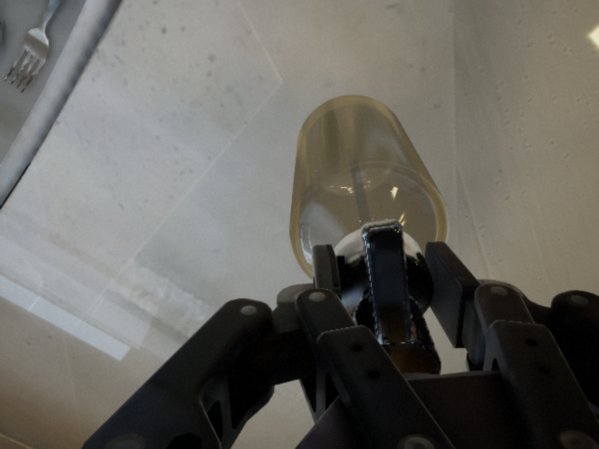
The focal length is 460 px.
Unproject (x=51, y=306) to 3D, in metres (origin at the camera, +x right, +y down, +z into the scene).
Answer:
(-0.211, 0.070, 0.388)

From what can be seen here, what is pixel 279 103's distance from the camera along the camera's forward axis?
0.301 m

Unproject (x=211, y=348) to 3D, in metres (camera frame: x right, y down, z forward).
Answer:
(-0.020, 0.028, 0.102)

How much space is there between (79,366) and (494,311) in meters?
0.414

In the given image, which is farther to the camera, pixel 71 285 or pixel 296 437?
pixel 296 437

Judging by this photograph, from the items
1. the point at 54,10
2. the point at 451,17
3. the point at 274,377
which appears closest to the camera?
the point at 274,377

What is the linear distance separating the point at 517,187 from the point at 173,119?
0.246 metres

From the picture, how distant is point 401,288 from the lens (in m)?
0.115

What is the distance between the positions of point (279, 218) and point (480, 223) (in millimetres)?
151

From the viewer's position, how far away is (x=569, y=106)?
0.298 meters

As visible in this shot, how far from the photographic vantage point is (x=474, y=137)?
310mm

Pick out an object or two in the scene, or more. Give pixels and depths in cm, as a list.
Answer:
- fork [37, 46]: 47.8 cm

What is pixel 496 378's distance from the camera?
9.5 centimetres

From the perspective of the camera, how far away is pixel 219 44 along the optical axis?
28.4 centimetres

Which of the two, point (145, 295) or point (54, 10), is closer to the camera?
point (145, 295)

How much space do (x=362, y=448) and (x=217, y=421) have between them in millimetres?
38

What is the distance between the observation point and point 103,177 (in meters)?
0.329

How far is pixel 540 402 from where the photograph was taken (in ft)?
0.259
